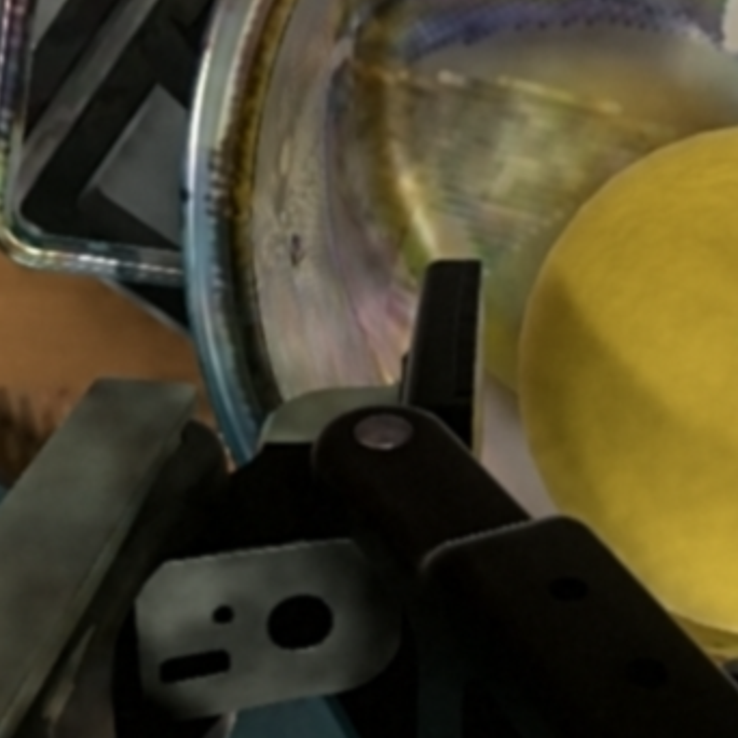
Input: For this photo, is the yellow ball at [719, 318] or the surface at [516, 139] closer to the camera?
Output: The yellow ball at [719, 318].
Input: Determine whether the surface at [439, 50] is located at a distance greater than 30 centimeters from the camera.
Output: Nope.
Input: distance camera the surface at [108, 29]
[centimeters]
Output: Around 21.7 centimeters.
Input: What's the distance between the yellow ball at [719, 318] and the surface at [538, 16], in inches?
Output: Around 2.4 inches.
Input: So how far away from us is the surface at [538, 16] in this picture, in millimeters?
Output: Around 191 millimeters.
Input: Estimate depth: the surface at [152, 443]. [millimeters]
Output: Around 114 millimeters.
